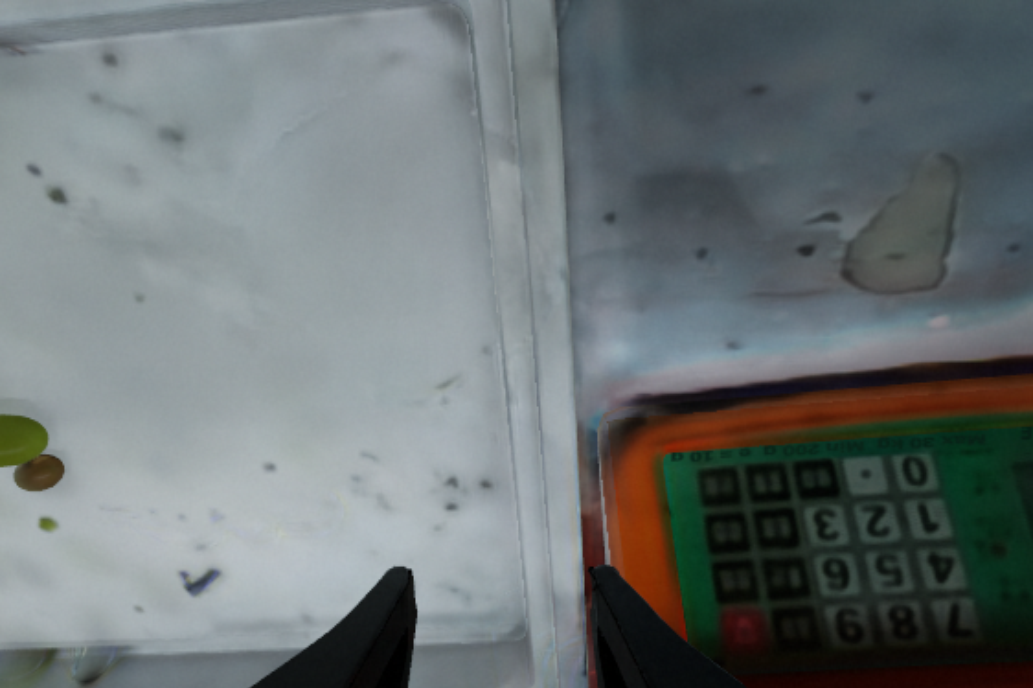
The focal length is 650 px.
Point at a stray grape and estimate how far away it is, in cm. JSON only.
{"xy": [50, 471], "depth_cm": 25.5}
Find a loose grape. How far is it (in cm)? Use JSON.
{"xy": [19, 447], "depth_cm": 24.3}
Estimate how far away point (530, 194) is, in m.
0.176
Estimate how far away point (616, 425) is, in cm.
24.3
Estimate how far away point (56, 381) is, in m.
0.248
